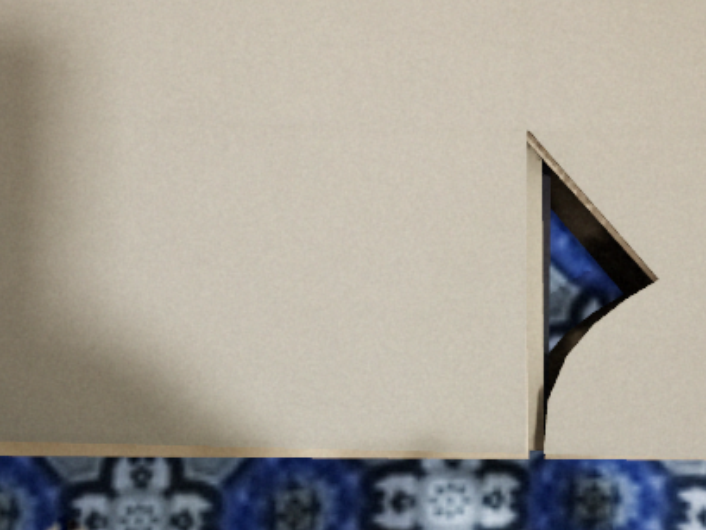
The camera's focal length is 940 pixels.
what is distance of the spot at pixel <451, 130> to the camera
Looks like 8.5 in.
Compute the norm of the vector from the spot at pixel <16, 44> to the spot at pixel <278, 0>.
Around 2.4 in.
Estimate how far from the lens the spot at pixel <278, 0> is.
Depth: 8.8 in.
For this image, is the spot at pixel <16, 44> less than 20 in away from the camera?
Yep
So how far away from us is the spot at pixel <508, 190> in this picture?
Roughly 8.4 in.
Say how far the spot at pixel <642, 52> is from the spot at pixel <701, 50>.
Roughly 0.5 in in a straight line.
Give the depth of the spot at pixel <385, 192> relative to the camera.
Close to 8.4 in.
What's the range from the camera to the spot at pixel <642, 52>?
The depth is 8.6 in.
